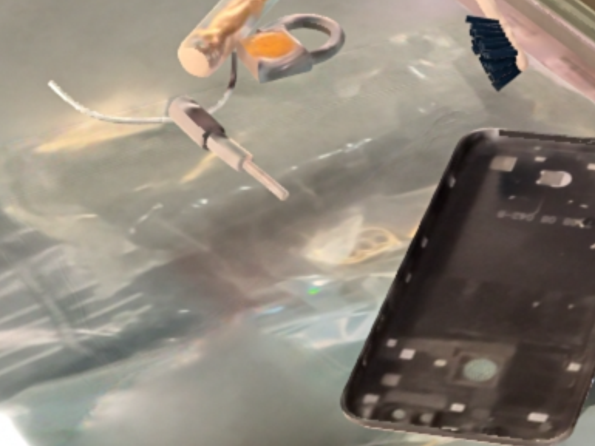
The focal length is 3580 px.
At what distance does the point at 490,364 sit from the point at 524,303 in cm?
3.1

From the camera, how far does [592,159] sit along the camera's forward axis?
1175 millimetres

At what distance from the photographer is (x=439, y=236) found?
3.774 feet

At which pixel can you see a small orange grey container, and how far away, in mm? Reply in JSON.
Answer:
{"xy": [266, 50], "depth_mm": 1224}

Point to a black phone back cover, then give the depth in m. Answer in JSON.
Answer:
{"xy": [537, 295], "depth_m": 1.123}

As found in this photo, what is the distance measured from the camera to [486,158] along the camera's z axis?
1.180 m

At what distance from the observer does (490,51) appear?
1206 millimetres

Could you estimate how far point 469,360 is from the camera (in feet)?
3.616

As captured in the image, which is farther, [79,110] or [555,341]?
[79,110]

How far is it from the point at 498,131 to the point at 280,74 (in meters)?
0.084

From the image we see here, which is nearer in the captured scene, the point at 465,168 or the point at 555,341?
the point at 555,341

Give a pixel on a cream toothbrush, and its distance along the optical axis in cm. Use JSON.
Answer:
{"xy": [489, 34], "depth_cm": 121.6}

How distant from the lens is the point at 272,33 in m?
1.231

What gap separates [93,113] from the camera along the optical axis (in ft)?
3.997

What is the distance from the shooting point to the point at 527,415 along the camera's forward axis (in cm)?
108.0

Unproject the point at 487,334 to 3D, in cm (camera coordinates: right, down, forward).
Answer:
(5.9, 3.5, 111.1)

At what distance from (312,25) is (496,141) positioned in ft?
0.309

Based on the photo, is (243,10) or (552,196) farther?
(243,10)

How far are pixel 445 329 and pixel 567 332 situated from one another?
0.125 feet

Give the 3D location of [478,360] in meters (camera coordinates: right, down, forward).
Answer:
(0.056, 0.042, 1.102)
